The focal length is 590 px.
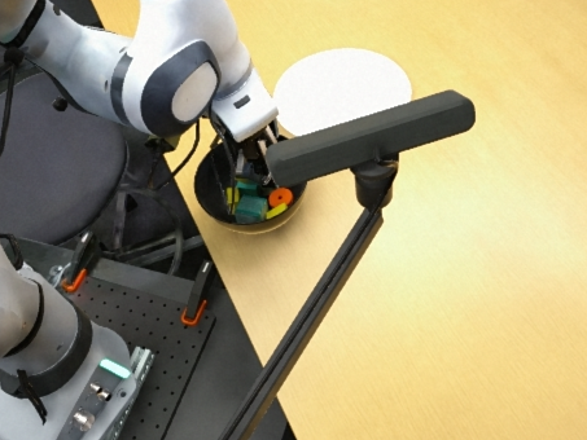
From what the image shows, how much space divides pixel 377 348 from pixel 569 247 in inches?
11.60

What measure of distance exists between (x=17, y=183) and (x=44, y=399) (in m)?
0.69

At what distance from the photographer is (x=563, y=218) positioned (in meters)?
0.82

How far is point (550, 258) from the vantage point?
31.29 inches

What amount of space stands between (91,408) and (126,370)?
0.07 meters

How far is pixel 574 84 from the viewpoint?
37.48 inches

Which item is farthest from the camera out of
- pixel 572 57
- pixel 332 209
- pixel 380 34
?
pixel 380 34

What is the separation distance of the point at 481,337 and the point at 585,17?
24.68 inches

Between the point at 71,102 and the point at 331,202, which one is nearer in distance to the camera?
the point at 71,102

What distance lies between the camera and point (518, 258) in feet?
2.63

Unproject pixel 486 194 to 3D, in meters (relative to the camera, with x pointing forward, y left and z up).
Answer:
(0.863, -0.280, 0.036)

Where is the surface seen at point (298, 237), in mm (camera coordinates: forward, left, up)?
(867, -7, -26)

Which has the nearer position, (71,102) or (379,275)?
(71,102)

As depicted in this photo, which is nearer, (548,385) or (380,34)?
(548,385)

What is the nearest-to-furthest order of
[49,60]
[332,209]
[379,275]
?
[49,60], [379,275], [332,209]

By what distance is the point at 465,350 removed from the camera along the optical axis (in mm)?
742

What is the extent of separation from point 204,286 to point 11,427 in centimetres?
33.0

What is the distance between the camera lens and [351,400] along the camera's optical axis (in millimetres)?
726

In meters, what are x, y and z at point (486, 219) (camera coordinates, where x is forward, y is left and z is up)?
(0.840, -0.273, 0.000)

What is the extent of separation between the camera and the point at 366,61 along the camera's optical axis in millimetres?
1035

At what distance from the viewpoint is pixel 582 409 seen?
0.69 meters

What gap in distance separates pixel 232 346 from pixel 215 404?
9.2 centimetres

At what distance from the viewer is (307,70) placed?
3.404 ft
